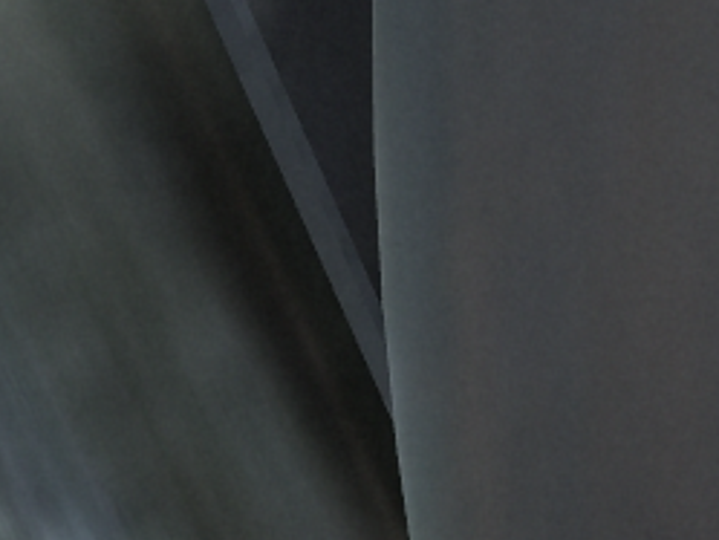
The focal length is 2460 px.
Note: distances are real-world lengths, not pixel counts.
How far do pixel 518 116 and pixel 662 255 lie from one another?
0.011 meters

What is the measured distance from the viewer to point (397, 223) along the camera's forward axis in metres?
0.133

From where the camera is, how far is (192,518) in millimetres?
192

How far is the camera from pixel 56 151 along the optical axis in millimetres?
183

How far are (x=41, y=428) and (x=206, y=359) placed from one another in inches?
0.55

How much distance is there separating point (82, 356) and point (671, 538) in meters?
0.083

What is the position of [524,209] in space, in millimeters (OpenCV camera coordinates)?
(8, -3, 116)

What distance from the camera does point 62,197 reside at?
0.184 meters

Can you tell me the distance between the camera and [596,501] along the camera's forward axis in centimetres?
11.5

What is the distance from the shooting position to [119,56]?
0.184 m

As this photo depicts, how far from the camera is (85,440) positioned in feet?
0.616

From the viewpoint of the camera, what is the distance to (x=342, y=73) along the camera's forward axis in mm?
180

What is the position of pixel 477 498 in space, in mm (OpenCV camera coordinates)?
(6, 11, 125)

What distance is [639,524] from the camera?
0.113m

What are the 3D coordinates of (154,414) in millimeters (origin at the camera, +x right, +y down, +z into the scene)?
(-16, 11, 189)
